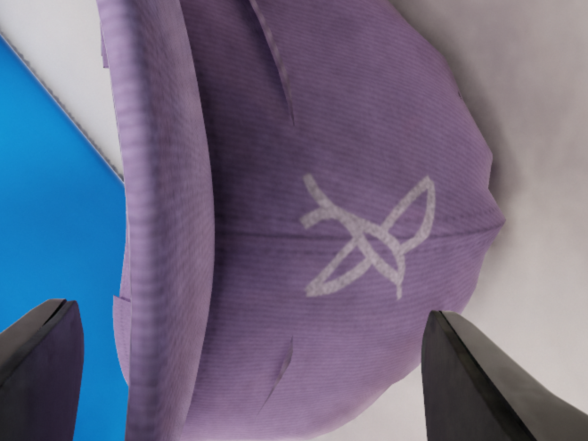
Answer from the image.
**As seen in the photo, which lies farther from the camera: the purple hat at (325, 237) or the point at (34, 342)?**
the purple hat at (325, 237)

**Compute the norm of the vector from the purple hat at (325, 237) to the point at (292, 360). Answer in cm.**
roughly 3.2 cm

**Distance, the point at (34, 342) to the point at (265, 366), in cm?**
roughly 9.3 cm

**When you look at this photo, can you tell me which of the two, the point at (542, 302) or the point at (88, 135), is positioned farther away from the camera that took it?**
the point at (88, 135)

